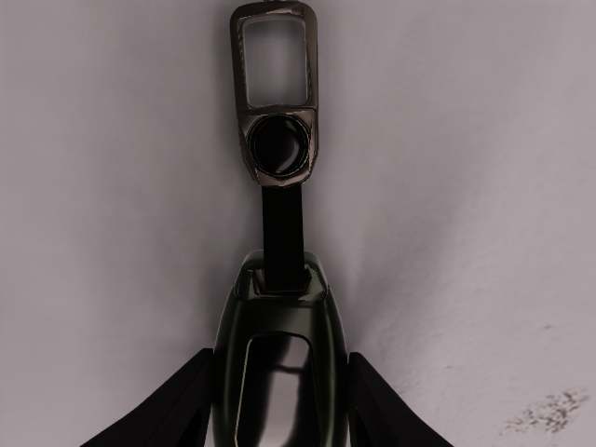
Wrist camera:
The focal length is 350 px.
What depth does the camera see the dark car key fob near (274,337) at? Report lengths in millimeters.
92 millimeters.
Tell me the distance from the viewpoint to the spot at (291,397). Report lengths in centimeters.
9.6 centimeters.
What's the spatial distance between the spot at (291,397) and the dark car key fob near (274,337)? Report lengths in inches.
0.7 inches.
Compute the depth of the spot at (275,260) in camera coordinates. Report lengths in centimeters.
8.8 centimeters.
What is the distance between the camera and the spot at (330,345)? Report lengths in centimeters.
9.3 centimeters.
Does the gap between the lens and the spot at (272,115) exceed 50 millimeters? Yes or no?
Yes.
